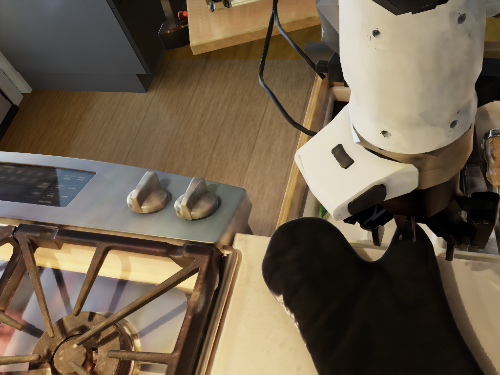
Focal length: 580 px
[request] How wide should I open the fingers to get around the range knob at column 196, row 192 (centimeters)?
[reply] 4.0 cm
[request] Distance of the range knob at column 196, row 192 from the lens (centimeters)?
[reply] 70.3 cm
